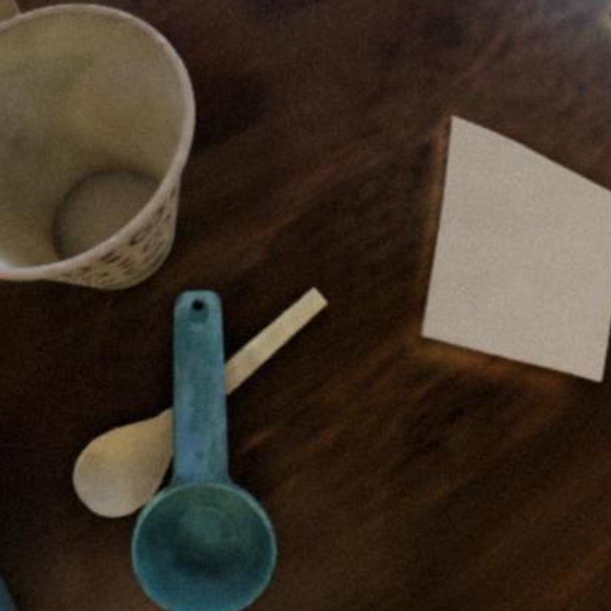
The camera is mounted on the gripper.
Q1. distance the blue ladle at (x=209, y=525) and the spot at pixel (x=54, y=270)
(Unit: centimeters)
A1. about 15.2 cm

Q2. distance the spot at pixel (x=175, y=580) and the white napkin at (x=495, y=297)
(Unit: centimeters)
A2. about 21.1 cm

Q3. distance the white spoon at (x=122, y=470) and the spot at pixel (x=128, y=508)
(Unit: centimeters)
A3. about 1.9 cm

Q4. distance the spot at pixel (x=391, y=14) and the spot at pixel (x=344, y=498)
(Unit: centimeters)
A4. about 27.4 cm

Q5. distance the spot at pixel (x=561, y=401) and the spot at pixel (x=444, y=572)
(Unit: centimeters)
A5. about 11.3 cm

